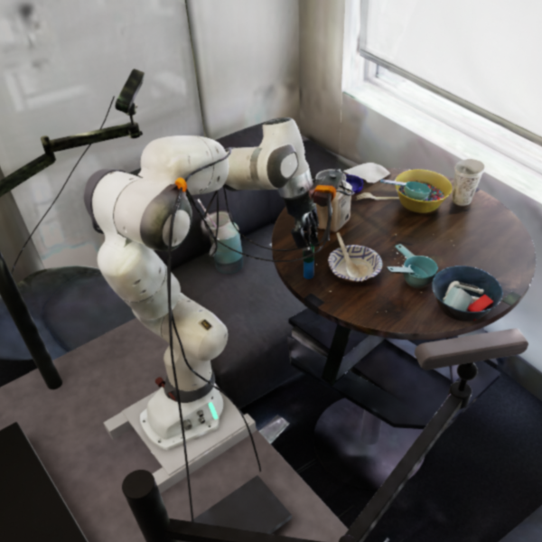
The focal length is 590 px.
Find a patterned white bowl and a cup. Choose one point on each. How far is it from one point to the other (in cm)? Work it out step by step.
Patterned white bowl: pixel (336, 256), depth ~ 166.5 cm
Cup: pixel (467, 176), depth ~ 176.7 cm
Gap in the image plane ~ 47.3 cm
Depth gap = 176.7 - 166.5 = 10.2 cm
Total distance = sqrt(gap in the image plane**2 + depth gap**2) = sqrt(47.3**2 + 10.2**2) = 48.4 cm
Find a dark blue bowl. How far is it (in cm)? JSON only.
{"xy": [480, 282], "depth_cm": 156.4}
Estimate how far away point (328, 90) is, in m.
2.91
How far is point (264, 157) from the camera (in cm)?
131.3
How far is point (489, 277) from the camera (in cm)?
154.4
